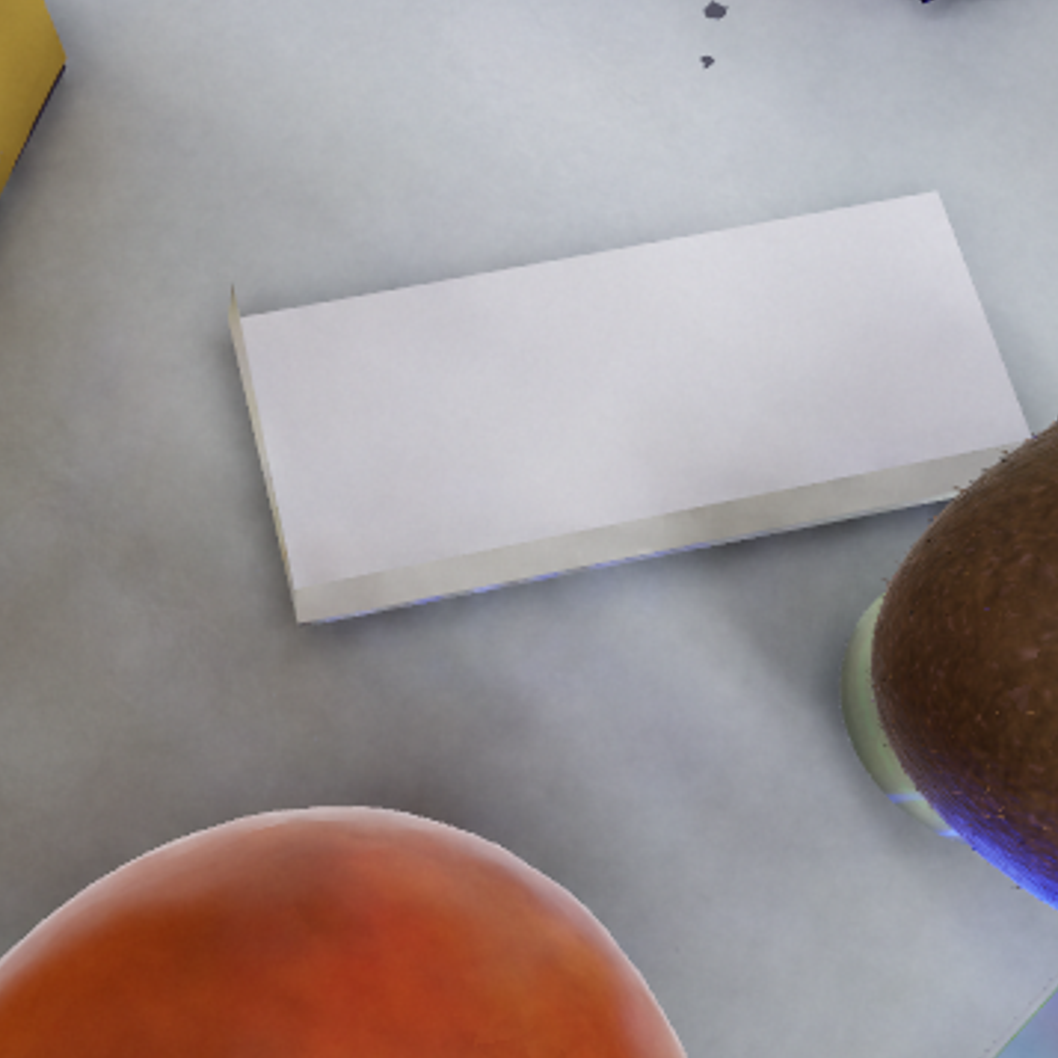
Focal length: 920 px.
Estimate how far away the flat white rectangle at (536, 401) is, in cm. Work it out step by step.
Real span ≈ 12.2 cm
Edges: (261, 456), (983, 313)
Span in the image = √((983 - 261)² + (456 - 313)²) = 736 px
Depth = focal length × real span / span in the image = 920 × 12.2 / 736 = 15.2 cm
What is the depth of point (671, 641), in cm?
14.6
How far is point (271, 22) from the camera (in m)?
0.170
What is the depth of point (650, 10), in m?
0.171
